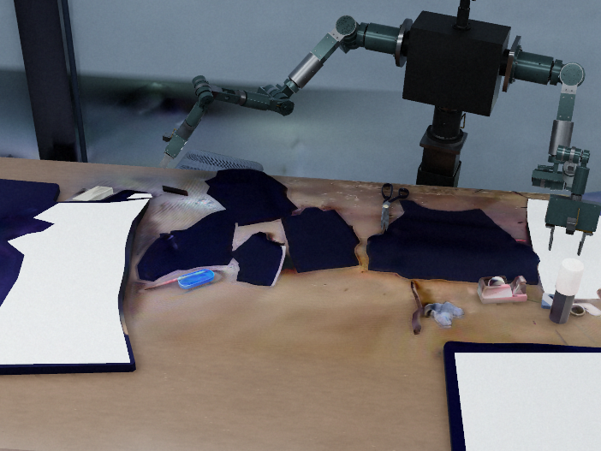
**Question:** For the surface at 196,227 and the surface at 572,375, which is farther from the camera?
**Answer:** the surface at 196,227

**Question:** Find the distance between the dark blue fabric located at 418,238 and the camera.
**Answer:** ~2.95m

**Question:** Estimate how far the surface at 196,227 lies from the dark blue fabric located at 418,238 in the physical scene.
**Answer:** ~0.73m

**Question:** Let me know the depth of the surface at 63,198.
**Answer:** ~3.06m

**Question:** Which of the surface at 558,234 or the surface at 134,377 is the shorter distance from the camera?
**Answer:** the surface at 134,377

